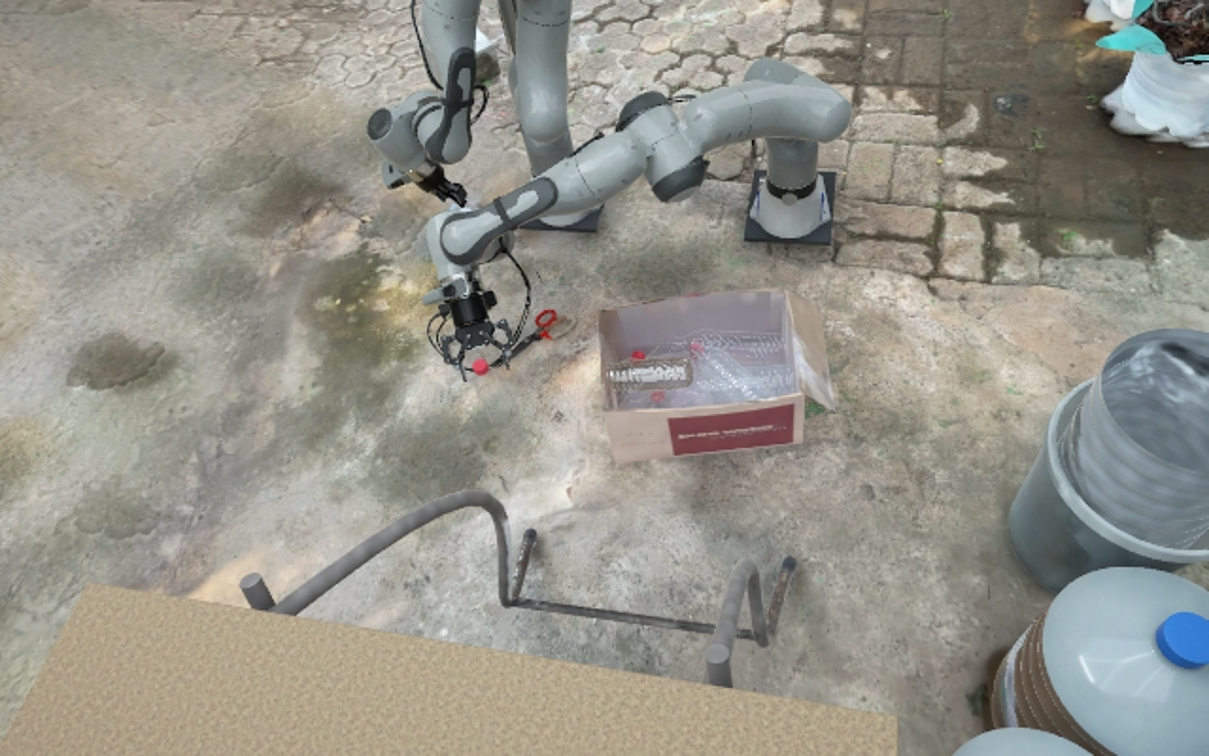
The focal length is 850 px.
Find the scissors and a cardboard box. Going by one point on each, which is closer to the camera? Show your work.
Scissors: pixel (541, 329), depth ≈ 195.5 cm
Cardboard box: pixel (631, 422), depth ≈ 161.4 cm
Depths: 161.4 < 195.5
Closer: cardboard box
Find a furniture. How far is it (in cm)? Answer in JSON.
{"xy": [127, 652], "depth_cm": 83.8}
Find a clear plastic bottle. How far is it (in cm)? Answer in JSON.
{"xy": [671, 375], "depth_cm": 165.3}
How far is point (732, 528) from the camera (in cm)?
161.4
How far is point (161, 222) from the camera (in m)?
2.390
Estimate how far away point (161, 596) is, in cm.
86.8
